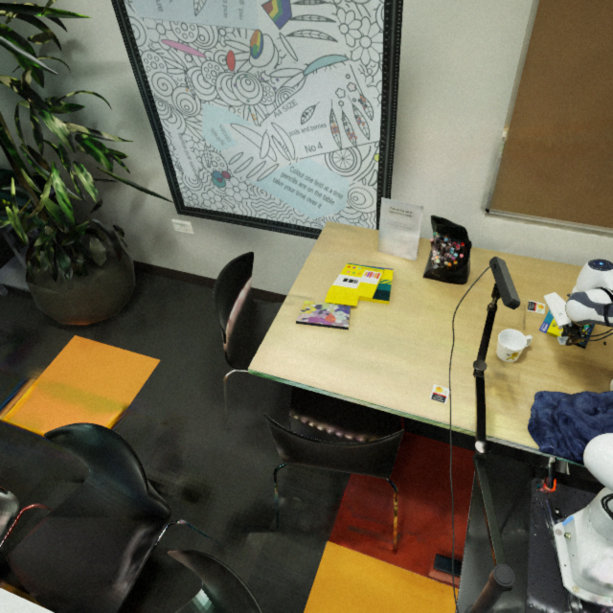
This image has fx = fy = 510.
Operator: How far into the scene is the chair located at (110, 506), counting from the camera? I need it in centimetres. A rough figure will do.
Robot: 191
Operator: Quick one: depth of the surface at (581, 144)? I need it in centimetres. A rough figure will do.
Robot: 182
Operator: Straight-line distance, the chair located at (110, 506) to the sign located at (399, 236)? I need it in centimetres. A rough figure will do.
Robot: 157
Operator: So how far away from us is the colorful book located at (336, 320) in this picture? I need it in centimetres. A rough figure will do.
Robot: 200
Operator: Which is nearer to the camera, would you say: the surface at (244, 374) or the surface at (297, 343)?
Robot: surface at (297, 343)
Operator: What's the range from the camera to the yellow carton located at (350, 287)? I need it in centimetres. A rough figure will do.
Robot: 211
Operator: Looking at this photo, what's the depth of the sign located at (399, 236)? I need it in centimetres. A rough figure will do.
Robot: 218
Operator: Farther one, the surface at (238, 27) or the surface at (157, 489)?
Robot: surface at (157, 489)
